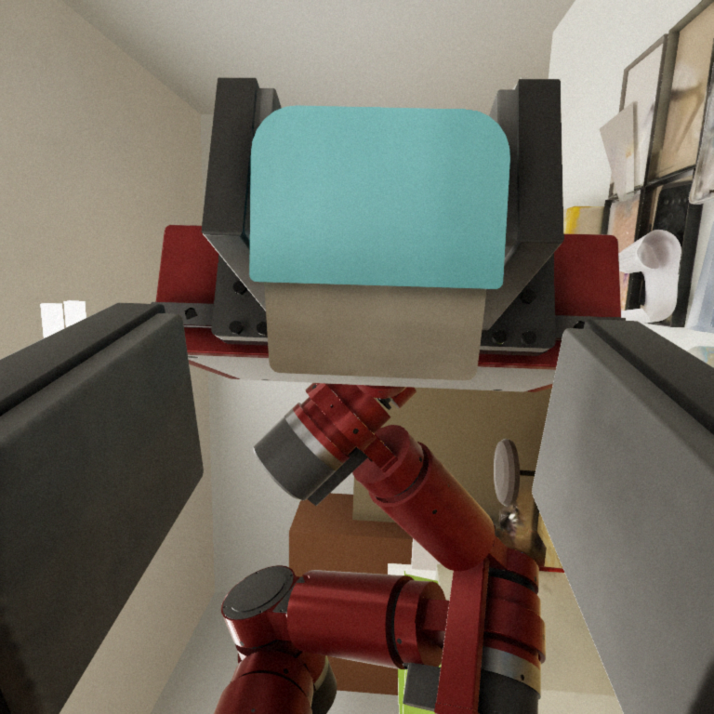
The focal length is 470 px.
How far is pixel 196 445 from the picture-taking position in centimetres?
7.0

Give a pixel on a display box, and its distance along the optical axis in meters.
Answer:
(663, 55), 0.564 meters

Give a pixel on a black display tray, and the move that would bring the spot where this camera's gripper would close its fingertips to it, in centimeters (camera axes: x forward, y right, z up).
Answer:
[685,275], offset (44.8, 36.2, 9.7)

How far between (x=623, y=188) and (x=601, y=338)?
2.324 feet

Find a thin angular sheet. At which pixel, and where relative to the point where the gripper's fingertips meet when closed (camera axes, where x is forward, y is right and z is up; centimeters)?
(613, 140), offset (60.5, 36.8, 31.9)

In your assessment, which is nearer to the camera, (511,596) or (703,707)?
(703,707)

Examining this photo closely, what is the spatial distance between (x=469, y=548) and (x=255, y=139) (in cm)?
40.1

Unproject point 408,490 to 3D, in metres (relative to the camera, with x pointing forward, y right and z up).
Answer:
(0.374, 0.041, -0.107)

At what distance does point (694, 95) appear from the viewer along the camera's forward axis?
524mm

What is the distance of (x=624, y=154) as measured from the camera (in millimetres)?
640

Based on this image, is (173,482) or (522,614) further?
(522,614)

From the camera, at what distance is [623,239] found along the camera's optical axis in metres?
0.64

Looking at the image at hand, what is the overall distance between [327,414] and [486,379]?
161mm

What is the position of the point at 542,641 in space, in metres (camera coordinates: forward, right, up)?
(0.408, 0.163, -0.249)

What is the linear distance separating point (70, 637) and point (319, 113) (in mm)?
71

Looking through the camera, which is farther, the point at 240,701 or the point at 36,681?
the point at 240,701

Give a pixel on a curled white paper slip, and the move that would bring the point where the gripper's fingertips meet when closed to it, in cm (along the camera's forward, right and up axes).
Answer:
[659, 277], offset (48.5, 35.7, 10.1)

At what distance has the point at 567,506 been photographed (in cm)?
5.7

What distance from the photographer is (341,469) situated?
1.194 ft

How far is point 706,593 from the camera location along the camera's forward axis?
0.03 m

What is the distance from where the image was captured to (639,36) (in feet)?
2.14
